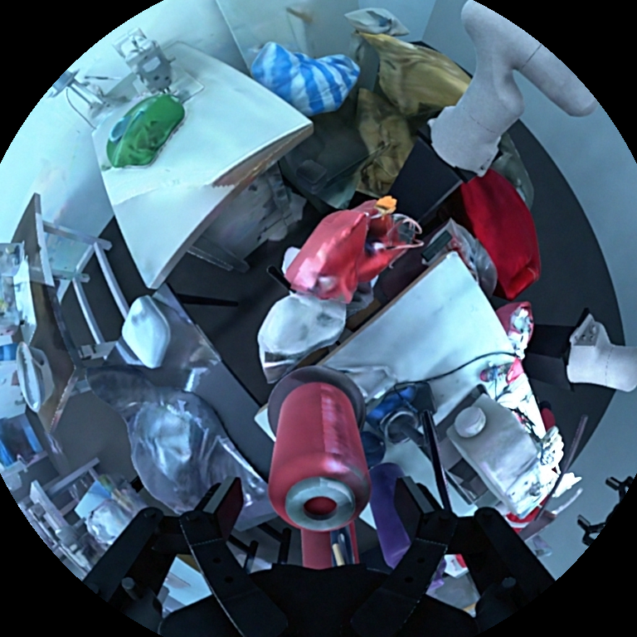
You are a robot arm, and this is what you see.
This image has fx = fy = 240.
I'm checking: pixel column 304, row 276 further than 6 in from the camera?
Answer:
yes
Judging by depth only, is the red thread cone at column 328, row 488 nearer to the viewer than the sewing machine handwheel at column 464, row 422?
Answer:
yes
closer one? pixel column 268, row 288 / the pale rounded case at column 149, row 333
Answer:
The pale rounded case at column 149, row 333 is nearer the lens.
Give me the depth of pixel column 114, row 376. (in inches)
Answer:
Looks like 20.8 in.
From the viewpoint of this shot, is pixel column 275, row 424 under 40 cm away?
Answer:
yes
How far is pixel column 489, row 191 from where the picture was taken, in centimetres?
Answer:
It's about 68.8 cm away.
